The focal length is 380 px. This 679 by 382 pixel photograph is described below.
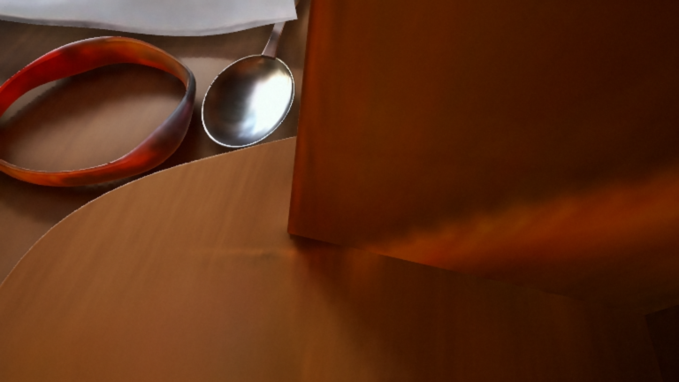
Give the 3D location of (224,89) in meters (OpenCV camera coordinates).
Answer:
(-0.057, -0.050, 0.189)

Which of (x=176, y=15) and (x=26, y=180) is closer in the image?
(x=26, y=180)

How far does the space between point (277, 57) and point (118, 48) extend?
74 millimetres

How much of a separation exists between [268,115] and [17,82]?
0.341ft

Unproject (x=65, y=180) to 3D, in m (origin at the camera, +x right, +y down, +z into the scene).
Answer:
(-0.104, -0.004, 0.146)

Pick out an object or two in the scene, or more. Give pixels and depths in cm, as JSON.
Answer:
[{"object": "silver spoon", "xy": [269, 98], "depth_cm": 19.3}]

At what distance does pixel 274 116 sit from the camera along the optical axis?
7.25 inches

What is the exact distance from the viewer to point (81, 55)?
0.566 feet

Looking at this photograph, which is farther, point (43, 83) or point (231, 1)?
point (231, 1)

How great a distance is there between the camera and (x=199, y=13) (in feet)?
0.700

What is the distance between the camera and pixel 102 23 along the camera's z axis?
0.618 ft

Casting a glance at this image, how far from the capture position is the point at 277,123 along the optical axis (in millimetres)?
179

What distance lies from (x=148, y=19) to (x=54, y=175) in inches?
4.07

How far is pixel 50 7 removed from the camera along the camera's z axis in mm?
188

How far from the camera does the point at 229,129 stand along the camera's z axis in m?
0.175

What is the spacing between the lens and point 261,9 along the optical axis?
0.706 ft

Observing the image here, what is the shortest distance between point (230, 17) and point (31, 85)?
0.100 metres

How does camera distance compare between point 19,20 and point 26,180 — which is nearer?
point 26,180
